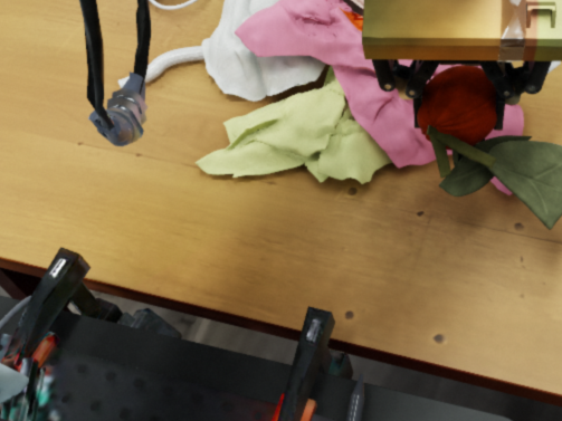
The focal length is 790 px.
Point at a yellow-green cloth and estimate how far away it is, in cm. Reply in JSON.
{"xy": [310, 136], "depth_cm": 74.3}
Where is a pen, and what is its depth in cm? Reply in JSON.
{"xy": [355, 405], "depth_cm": 59.5}
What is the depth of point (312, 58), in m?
0.780
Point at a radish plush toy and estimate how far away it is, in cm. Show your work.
Pixel: (467, 94)
Edge pixels: (422, 94), (561, 216)
Apparent size = √((561 − 422)² + (216 − 94)²) = 185 px
Actual size ≈ 14.6 cm
Distance = focal length × actual size / apparent size = 790 × 14.6 / 185 = 62.3 cm
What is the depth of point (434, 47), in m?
0.466
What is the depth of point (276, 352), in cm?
164.8
